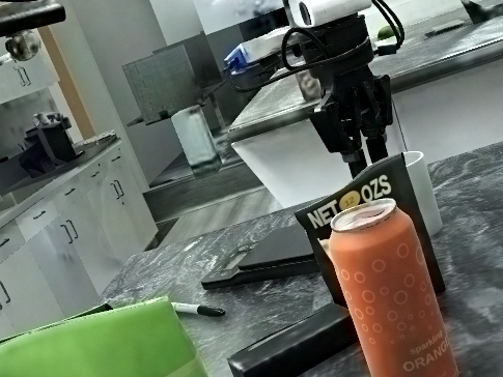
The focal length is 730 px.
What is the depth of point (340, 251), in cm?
52.5
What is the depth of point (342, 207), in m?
0.712
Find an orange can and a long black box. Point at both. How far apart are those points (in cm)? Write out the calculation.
Orange can: pixel (384, 270), depth ≈ 51.9 cm
Long black box: pixel (270, 357), depth ≈ 66.8 cm
Offset across the image ≈ 11.7 cm
Depth offset = 66.8 - 51.9 = 14.9 cm
Total distance = √(offset across the image² + depth offset²) = √(11.7² + 14.9²) = 18.9 cm
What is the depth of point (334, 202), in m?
0.708
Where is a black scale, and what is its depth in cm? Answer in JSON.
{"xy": [252, 263], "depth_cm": 94.8}
